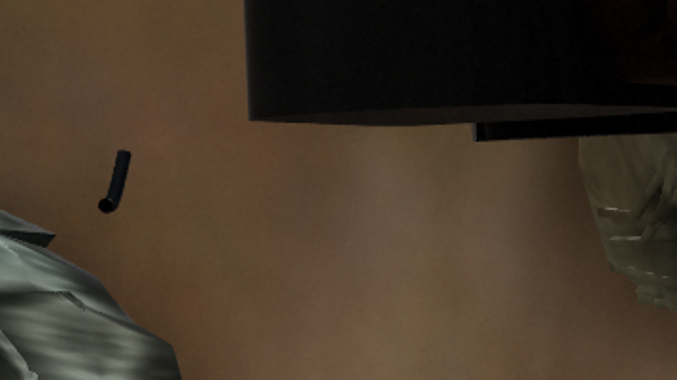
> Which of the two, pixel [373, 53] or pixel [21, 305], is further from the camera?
pixel [21, 305]
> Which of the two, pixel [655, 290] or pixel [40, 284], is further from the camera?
pixel [655, 290]
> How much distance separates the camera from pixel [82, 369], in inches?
6.0 inches
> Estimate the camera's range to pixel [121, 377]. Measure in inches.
6.3 inches
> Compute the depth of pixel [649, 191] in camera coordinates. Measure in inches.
7.2 inches
